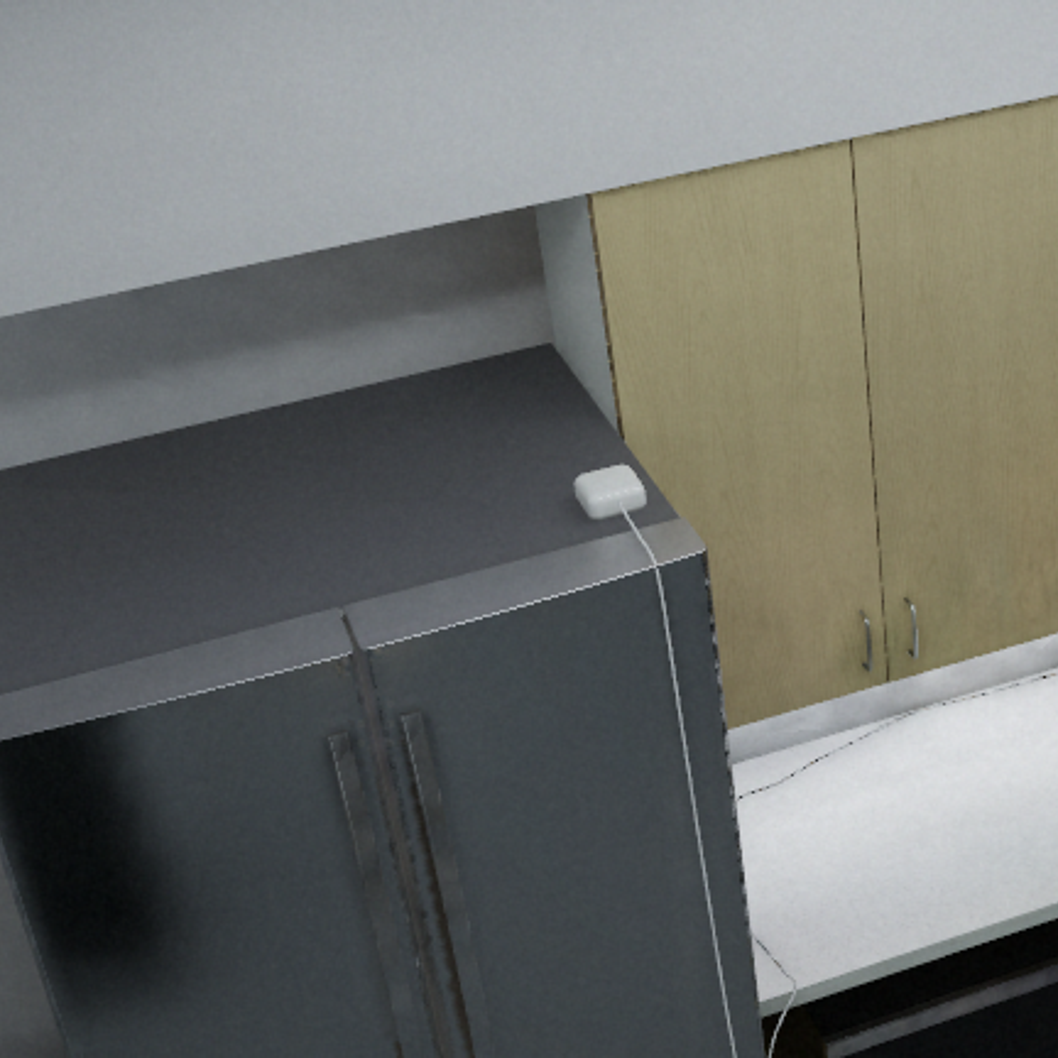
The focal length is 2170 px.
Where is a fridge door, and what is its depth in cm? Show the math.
Position in the image: (268, 875)
Endpoints: (22, 924), (394, 831)
Apparent size = √((394 − 22)² + (924 − 831)²) = 383 px
True size ≈ 44.8 cm
Depth = focal length × true size ÷ apparent size = 2170 × 44.8 ÷ 383 = 253.8 cm
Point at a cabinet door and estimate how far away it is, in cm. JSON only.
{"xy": [1000, 527], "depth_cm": 340.6}
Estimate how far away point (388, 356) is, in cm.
327.1
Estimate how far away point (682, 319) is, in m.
3.023
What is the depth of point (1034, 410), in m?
3.328
